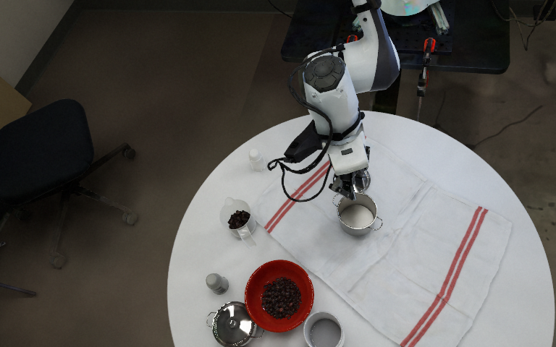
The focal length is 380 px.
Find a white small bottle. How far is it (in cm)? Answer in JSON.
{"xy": [257, 157], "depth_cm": 104.3}
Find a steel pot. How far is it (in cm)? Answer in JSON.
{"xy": [363, 219], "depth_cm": 96.8}
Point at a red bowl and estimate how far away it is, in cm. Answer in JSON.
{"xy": [259, 281], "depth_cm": 91.7}
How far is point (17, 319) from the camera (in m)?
1.812
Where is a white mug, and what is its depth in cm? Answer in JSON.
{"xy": [317, 322], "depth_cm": 87.0}
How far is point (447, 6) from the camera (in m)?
1.060
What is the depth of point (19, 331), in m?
1.780
